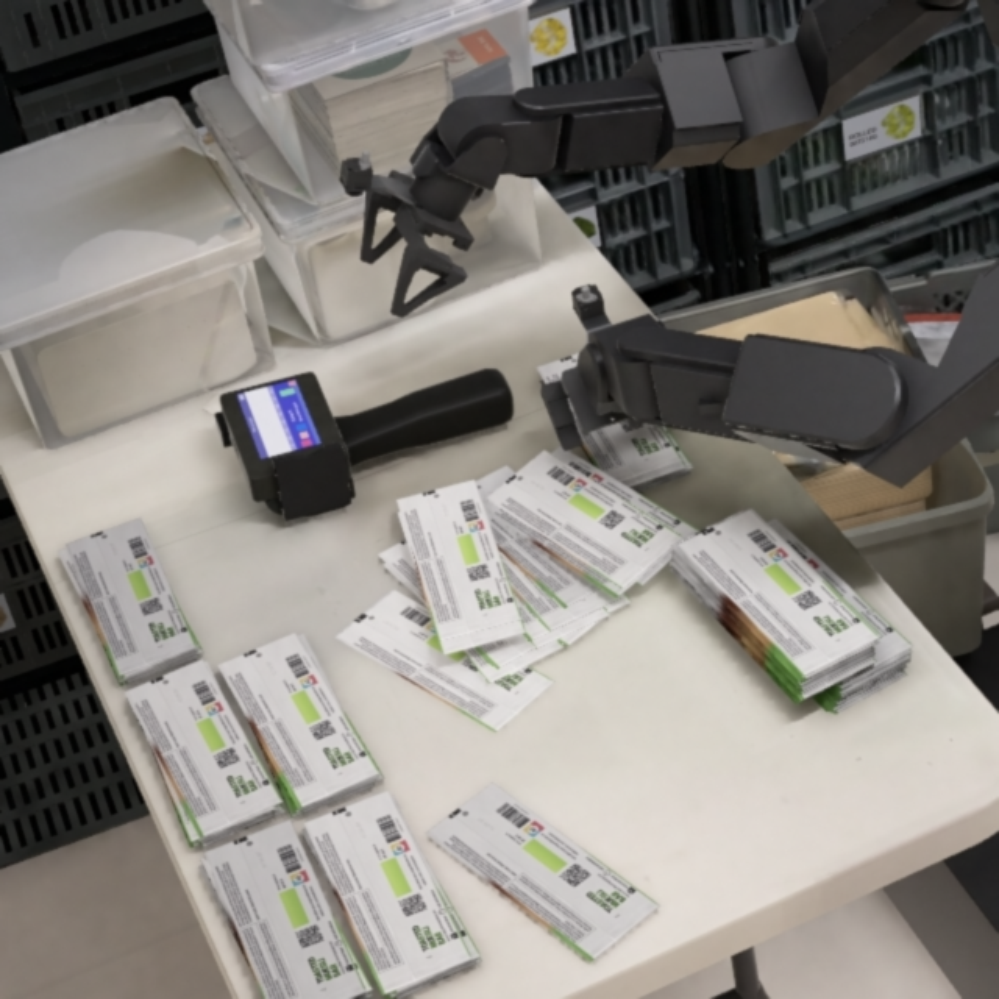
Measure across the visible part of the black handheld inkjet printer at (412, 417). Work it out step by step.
Actual size ≈ 28.0 cm
Opposite edges: (238, 461), (511, 393)
Size in pixels = √((511 − 238)² + (461 − 393)²) = 281 px
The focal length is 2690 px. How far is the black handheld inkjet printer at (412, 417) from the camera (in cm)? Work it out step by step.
Depth = focal length × actual size / size in pixels = 2690 × 28.0 / 281 = 268.0 cm
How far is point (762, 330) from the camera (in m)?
3.154
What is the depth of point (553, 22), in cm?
330.7
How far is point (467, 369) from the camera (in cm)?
278.1
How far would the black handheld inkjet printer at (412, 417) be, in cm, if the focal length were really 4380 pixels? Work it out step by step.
Depth = focal length × actual size / size in pixels = 4380 × 28.0 / 281 = 436.4 cm
